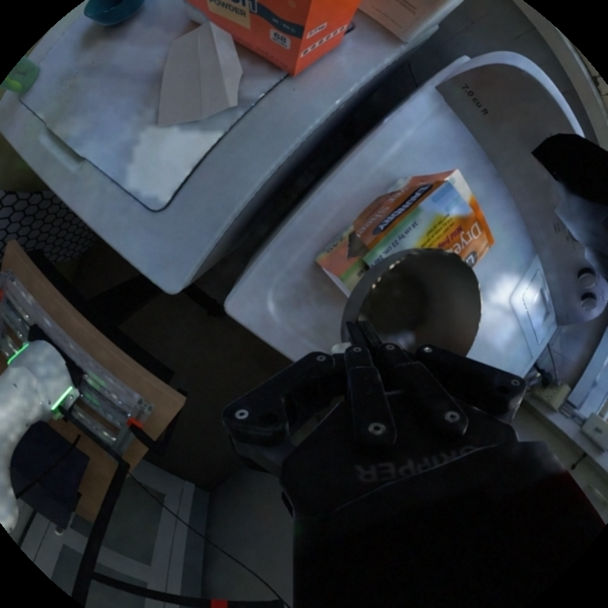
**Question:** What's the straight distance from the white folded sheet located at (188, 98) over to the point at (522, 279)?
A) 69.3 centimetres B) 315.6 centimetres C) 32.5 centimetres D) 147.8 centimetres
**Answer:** A

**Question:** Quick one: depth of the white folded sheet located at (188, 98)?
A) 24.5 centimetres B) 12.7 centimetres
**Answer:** A

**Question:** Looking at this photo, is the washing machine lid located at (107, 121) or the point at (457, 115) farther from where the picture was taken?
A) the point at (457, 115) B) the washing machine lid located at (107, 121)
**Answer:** A

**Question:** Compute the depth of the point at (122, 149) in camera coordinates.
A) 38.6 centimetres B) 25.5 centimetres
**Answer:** B

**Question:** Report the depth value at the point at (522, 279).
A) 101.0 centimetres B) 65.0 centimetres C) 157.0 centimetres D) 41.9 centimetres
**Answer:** D

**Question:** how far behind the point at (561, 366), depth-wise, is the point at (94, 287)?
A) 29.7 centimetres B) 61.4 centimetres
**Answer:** B

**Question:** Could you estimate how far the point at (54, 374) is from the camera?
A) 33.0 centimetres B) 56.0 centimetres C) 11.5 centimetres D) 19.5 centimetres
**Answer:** A

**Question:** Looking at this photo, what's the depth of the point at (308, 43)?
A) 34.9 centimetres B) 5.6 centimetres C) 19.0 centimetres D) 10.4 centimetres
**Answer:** C

